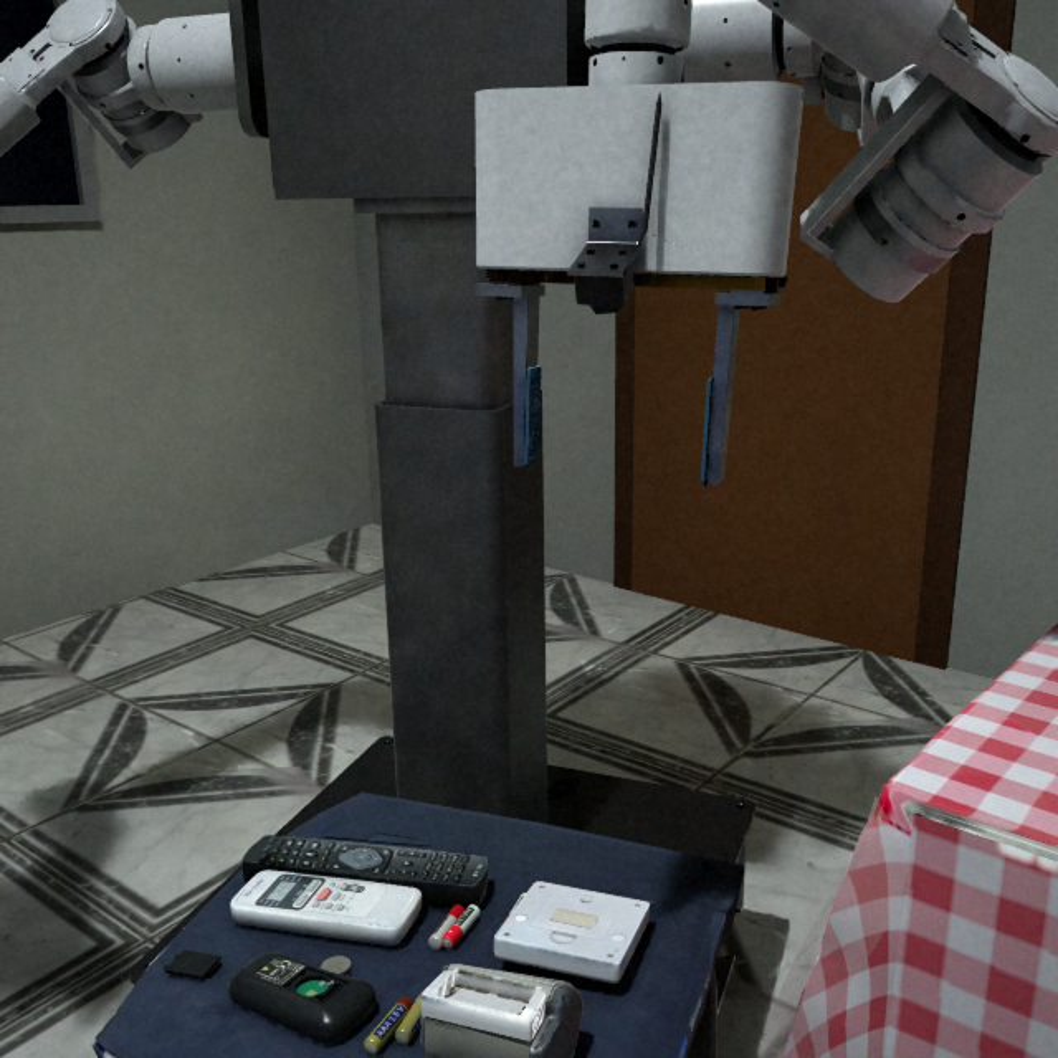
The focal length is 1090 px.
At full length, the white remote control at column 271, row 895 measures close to 13.1 centimetres.
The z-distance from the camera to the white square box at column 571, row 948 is 69.4 centimetres.
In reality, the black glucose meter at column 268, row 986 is 4.3 centimetres wide.
